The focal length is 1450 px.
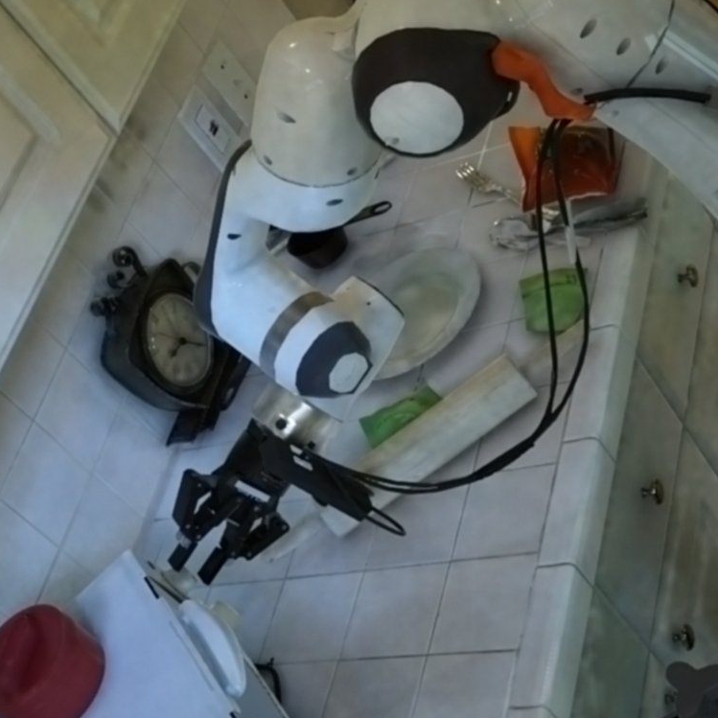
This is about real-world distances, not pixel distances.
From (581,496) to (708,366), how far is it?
17.45 inches

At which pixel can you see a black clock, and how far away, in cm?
(145, 331), 183.1 cm

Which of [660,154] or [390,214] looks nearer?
[660,154]

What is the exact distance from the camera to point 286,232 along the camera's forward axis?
2125mm

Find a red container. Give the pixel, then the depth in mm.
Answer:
(13,673), 1351 mm

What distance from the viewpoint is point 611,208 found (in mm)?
1726

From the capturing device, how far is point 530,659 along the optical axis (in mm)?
1380

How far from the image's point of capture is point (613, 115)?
3.609 ft

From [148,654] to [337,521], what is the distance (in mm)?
309

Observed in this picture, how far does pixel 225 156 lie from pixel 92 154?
2.250 ft

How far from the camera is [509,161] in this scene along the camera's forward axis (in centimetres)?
192.8

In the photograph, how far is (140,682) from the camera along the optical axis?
135.0 cm

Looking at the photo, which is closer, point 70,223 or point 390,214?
point 70,223

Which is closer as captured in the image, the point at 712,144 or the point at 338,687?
the point at 712,144

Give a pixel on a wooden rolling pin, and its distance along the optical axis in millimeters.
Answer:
(466, 416), 1581 millimeters

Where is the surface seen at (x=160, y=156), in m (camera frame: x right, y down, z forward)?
(-0.274, -0.279, 1.997)

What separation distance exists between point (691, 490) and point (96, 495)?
726mm

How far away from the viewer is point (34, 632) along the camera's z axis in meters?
1.383

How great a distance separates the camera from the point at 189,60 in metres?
2.084

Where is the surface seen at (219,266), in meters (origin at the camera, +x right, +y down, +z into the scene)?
(-0.134, -0.089, 1.388)
